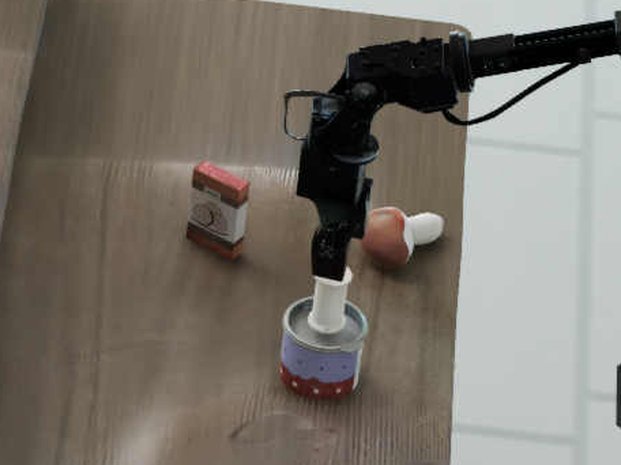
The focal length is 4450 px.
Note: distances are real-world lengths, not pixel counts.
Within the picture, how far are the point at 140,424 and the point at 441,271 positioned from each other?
1.086 ft

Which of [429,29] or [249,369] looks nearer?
[249,369]

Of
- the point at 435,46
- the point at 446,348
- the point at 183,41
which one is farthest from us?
the point at 183,41

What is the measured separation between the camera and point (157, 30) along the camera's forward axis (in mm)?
3938

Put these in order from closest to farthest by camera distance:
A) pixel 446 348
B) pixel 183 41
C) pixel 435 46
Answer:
pixel 435 46 → pixel 446 348 → pixel 183 41

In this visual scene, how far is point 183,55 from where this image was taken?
3.913 meters

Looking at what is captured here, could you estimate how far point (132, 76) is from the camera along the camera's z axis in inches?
152.80

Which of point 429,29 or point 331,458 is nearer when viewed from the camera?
point 331,458

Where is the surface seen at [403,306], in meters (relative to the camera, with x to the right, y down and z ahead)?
(0.077, 0.061, 3.673)

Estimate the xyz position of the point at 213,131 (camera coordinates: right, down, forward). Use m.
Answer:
(-0.084, -0.087, 3.832)

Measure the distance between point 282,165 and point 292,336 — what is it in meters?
0.298

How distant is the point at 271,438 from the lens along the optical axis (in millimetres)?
3528

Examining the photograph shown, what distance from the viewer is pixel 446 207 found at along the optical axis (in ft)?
12.408

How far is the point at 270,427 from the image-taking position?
3538mm

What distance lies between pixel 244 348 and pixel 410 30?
1.573 ft

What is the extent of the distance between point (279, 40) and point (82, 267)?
0.375 meters

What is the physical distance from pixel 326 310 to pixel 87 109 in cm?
40.3

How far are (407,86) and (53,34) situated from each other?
607 mm

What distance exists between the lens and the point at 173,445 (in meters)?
3.510

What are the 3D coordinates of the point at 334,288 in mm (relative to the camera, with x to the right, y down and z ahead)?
(19, 45, 3519)

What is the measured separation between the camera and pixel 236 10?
13.037 feet

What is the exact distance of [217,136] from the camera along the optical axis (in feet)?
12.555
